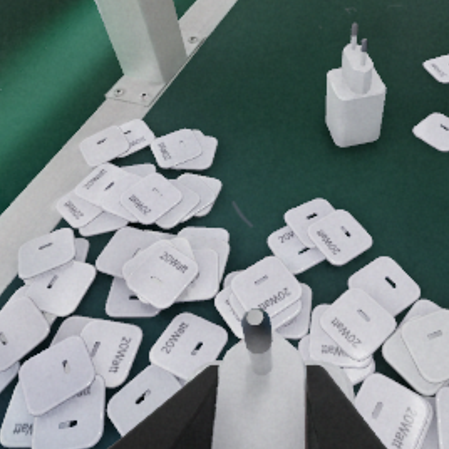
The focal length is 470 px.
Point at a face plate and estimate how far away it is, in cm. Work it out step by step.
Pixel: (136, 196)
Edges: (130, 214), (170, 182)
Span in the image = sqrt((170 - 130)^2 + (214 - 182)^2) = 51 px
True span: about 3.1 cm
Depth = focal length * true span / span in the image = 470 * 3.1 / 51 = 28.6 cm
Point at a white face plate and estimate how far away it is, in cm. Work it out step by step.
Pixel: (389, 268)
Edges: (363, 266), (405, 308)
Span in the image = sqrt((405 - 363)^2 + (308 - 266)^2) = 59 px
True span: about 3.1 cm
Depth = focal length * true span / span in the image = 470 * 3.1 / 59 = 24.7 cm
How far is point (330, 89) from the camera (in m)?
0.312
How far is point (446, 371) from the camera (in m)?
0.221
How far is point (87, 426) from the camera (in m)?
0.213
